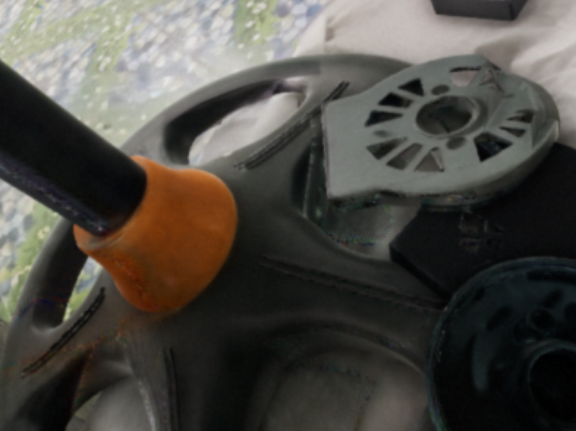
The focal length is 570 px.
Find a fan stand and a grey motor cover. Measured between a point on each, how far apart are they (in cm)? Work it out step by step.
Fan stand: pixel (252, 244), depth ~ 33.8 cm
Grey motor cover: pixel (510, 166), depth ~ 31.6 cm
Difference across the image ~ 15.1 cm
Depth difference = 33.8 - 31.6 = 2.2 cm
Straight-line distance = sqrt(difference across the image**2 + depth difference**2) = sqrt(15.1**2 + 2.2**2) = 15.3 cm
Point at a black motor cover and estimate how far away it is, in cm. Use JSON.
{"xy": [541, 214], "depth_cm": 31.0}
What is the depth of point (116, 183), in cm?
29.3
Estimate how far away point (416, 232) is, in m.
0.32
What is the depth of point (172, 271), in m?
0.32
